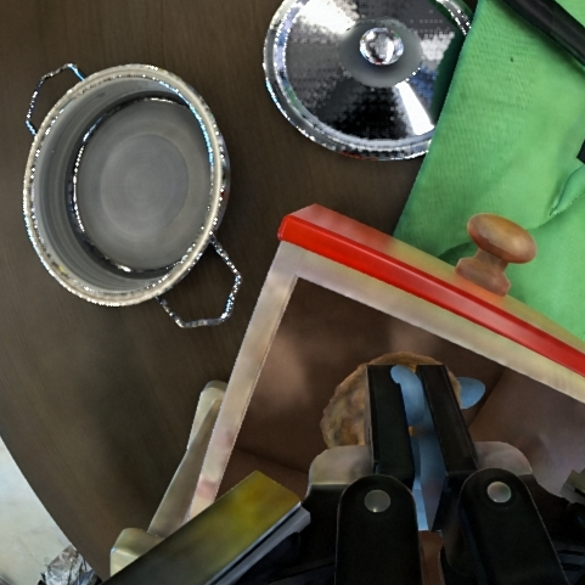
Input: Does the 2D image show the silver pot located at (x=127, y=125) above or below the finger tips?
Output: above
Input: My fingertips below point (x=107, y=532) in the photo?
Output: no
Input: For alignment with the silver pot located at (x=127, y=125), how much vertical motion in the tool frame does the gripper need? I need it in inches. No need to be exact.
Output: up: 3
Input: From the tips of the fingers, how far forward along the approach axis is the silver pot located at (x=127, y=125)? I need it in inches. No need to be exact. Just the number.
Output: 4
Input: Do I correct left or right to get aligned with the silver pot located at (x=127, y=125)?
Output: left
